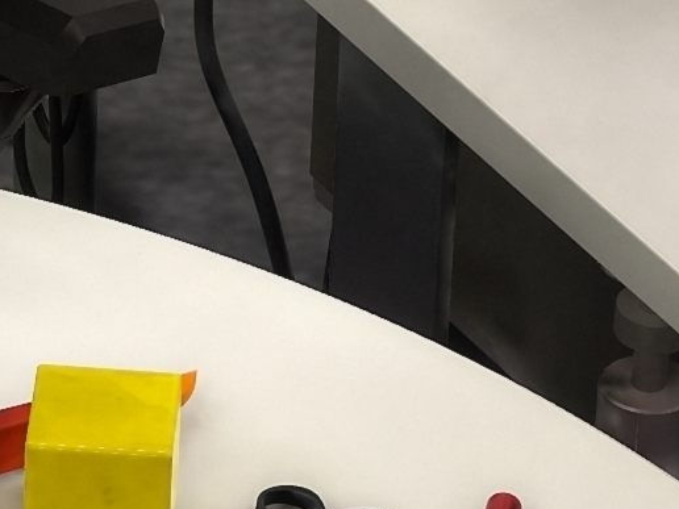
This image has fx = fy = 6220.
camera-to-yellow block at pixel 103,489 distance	2.1 meters
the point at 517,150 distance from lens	2.3 meters
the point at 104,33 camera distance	2.1 meters
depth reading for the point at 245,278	2.3 meters
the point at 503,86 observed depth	2.3 meters
